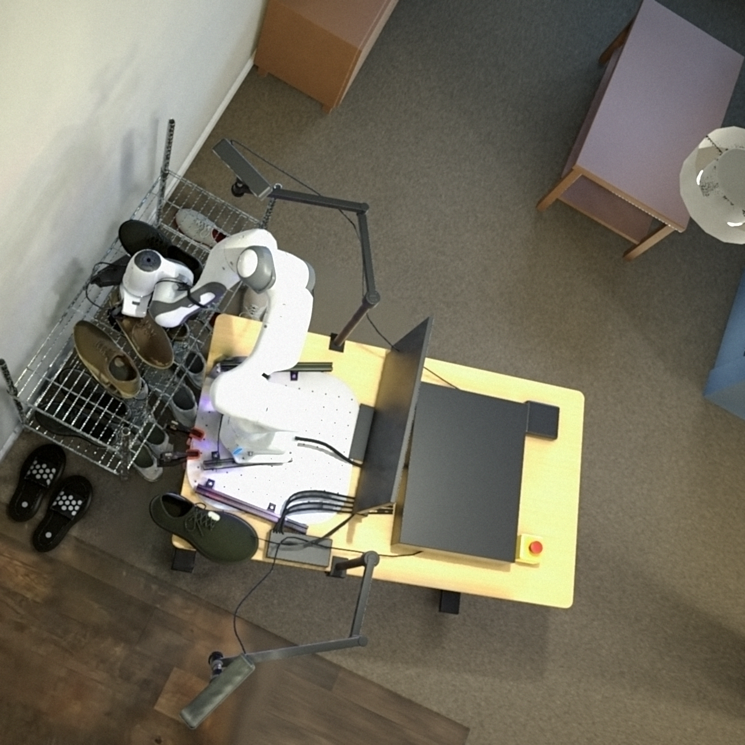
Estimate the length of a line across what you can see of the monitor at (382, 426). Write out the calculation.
Real span ≈ 52.7 cm
Edges: (364, 518), (401, 338)
Span in the image = √((401 - 364)² + (518 - 338)²) = 184 px
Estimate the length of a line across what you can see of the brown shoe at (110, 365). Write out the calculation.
Real span ≈ 12.3 cm
Edges: (95, 378), (127, 352)
Span in the image = √((127 - 95)² + (378 - 352)²) = 41 px
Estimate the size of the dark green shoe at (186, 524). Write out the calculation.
Real span ≈ 30.7 cm
Edges: (149, 511), (257, 550)
Span in the image = √((257 - 149)² + (550 - 511)²) = 115 px
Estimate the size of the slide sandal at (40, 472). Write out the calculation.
Real span ≈ 29.1 cm
Edges: (11, 516), (58, 445)
Span in the image = √((58 - 11)² + (516 - 445)²) = 85 px
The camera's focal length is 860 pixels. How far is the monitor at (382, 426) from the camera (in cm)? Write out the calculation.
Distance from the camera = focal length · real span / span in the image = 860 · 52.7 / 184 = 246.3 cm
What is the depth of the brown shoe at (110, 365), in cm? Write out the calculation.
Distance from the camera = focal length · real span / span in the image = 860 · 12.3 / 41 = 258.0 cm
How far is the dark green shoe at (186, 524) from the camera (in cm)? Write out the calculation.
Distance from the camera = focal length · real span / span in the image = 860 · 30.7 / 115 = 229.6 cm
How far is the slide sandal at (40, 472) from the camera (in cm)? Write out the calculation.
Distance from the camera = focal length · real span / span in the image = 860 · 29.1 / 85 = 294.4 cm
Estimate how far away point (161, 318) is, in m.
2.320
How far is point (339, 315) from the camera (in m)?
3.597
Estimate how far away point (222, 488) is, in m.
2.410
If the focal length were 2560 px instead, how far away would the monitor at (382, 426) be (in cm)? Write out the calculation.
Distance from the camera = focal length · real span / span in the image = 2560 · 52.7 / 184 = 733.2 cm
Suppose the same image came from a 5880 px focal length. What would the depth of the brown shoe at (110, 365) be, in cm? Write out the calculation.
Distance from the camera = focal length · real span / span in the image = 5880 · 12.3 / 41 = 1764.0 cm
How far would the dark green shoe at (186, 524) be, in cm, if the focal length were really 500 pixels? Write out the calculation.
Distance from the camera = focal length · real span / span in the image = 500 · 30.7 / 115 = 133.5 cm
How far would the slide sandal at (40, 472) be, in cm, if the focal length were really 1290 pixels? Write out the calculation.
Distance from the camera = focal length · real span / span in the image = 1290 · 29.1 / 85 = 441.6 cm
